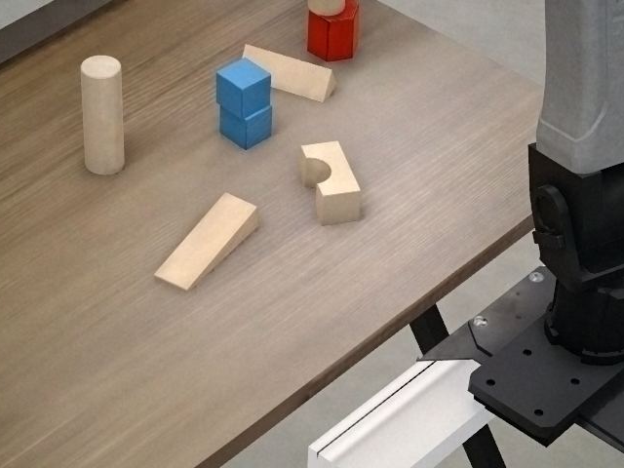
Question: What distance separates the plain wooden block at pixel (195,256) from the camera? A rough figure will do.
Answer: It's about 5 feet away.

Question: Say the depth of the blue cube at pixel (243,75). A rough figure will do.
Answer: The depth is 5 feet.

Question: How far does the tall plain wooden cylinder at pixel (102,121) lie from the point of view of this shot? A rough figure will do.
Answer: It's roughly 5 feet from the lens.

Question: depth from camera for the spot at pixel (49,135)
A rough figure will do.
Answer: Its depth is about 5 feet.

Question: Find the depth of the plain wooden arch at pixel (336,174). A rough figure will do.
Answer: Approximately 5 feet.

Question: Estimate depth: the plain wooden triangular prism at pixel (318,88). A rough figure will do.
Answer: 5 feet from the camera.

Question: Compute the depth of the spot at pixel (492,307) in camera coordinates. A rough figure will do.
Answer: Around 5 feet.

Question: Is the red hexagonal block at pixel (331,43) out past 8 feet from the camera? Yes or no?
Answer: No.

